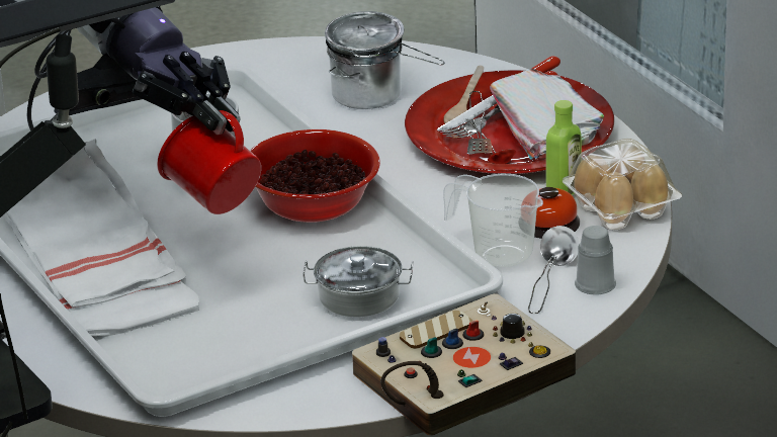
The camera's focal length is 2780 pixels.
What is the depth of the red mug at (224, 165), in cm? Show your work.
Physical span ≈ 11.2 cm
Edges: (174, 129), (254, 188)
Span in pixels = √((254 - 174)² + (188 - 129)²) = 99 px
Distance = focal length × physical span / span in pixels = 2780 × 11.2 / 99 = 314.5 cm
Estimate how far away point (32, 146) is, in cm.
244.9
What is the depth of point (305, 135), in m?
3.34
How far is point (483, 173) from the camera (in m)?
3.36
